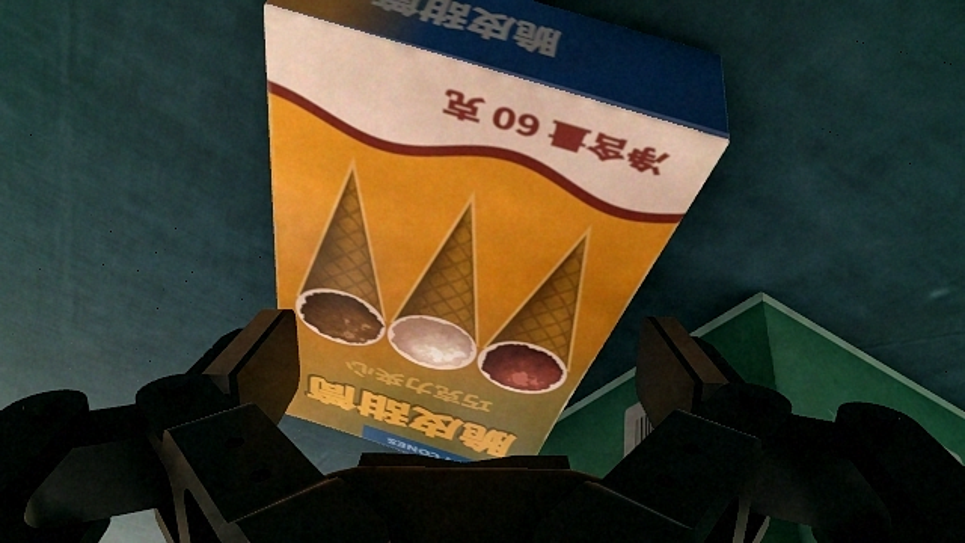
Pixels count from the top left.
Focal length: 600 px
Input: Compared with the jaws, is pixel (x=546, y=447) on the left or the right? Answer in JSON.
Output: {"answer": "right"}
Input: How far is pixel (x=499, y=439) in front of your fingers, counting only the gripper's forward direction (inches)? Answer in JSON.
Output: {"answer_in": 0.9}
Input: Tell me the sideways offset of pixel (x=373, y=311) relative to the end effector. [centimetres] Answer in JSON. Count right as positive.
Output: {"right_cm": -2.5}
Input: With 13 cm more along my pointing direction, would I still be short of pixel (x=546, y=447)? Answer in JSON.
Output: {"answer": false}
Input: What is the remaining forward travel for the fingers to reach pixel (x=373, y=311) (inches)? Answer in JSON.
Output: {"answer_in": 0.2}
